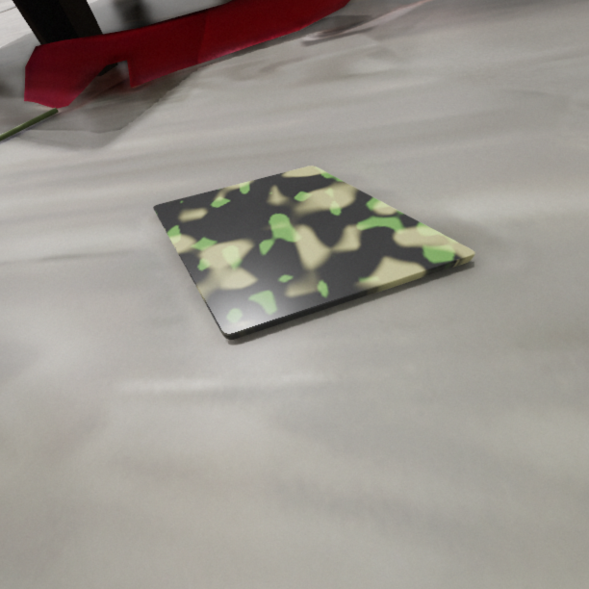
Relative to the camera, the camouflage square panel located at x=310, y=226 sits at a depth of 13.9 centimeters.
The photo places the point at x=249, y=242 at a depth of 13.6 centimeters.
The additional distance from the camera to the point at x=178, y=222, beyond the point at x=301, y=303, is 3.8 centimeters.
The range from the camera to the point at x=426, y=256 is 12.1 centimeters.
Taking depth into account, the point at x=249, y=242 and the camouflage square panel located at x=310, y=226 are 3.2 centimeters apart.
